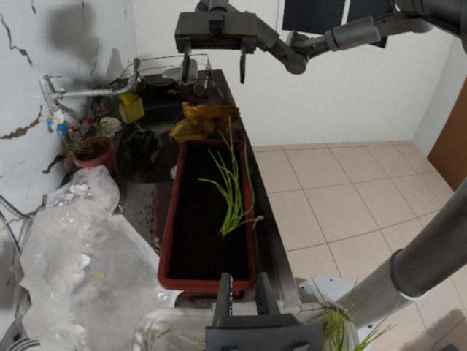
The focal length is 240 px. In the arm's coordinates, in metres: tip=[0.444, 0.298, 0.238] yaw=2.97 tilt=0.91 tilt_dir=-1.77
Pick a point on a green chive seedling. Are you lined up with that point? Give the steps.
Green chive seedling: pixel (220, 233)
Going straight down, the gripper lands at: (234, 323)
Gap right in the picture: about -0.022 m
Gap up in the picture: about 0.144 m
Picture right, in the arm's axes = (cos(yaw), sin(yaw)) = (cos(2.97), sin(2.97)) = (-0.985, 0.171)
Picture up, in the arm's axes = (-sin(yaw), cos(yaw)) = (-0.171, -0.985)
Move = gap right * picture right + gap up * picture up = -0.022 * (-0.985, 0.171) + 0.144 * (-0.171, -0.985) = (-0.003, -0.146) m
New position = tip + move = (0.444, 0.298) + (-0.003, -0.146) = (0.441, 0.152) m
Length of the move = sqrt((-0.003)^2 + (-0.146)^2) = 0.146 m
Lined up (within 0.02 m)? 0.146 >= 0.02, so no
